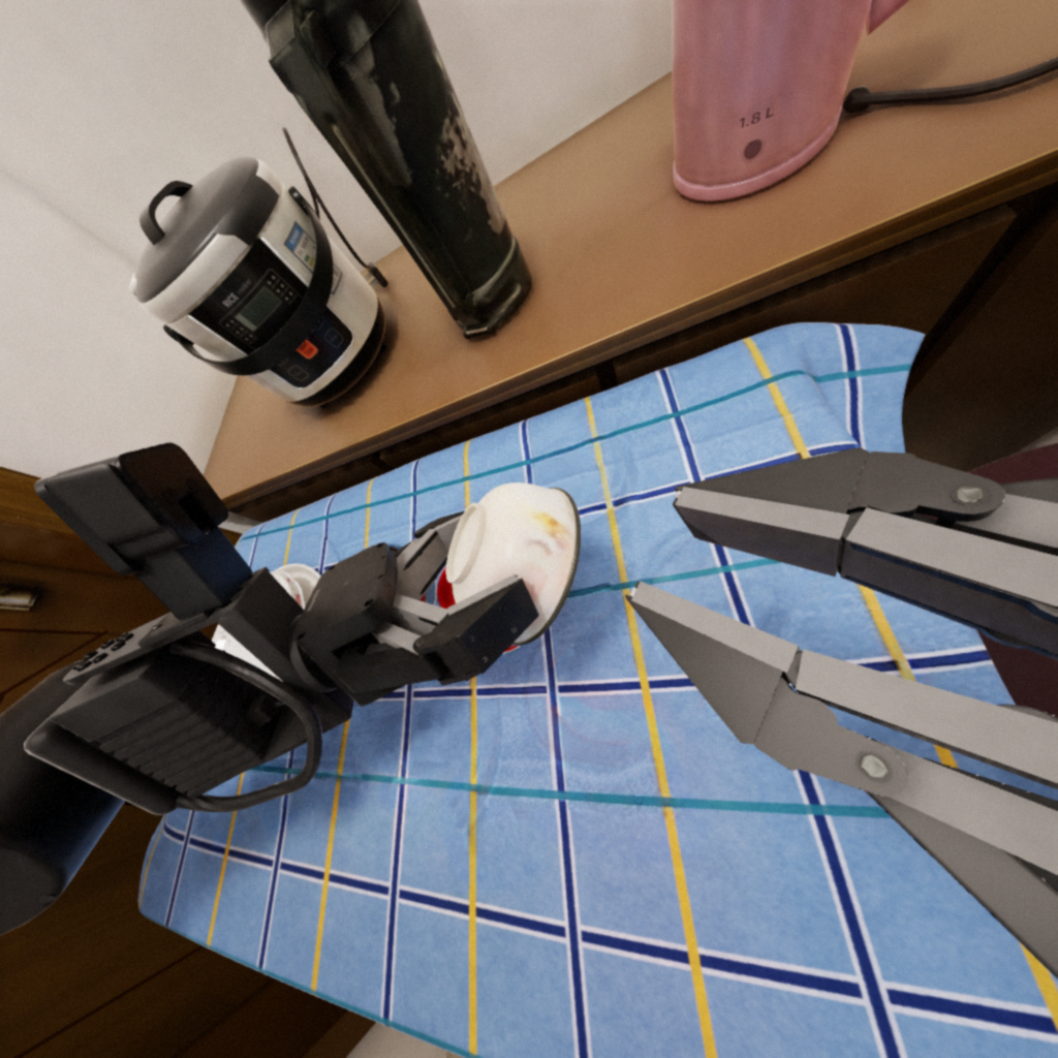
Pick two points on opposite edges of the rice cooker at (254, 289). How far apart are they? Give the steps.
Real span: about 23.0 cm
Edges: (187, 351), (323, 226)
Apparent span = sqrt((323 - 187)^2 + (351 - 226)^2) = 185 px
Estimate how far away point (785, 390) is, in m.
0.30
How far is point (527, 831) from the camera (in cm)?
26.8
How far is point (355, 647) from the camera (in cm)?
17.1
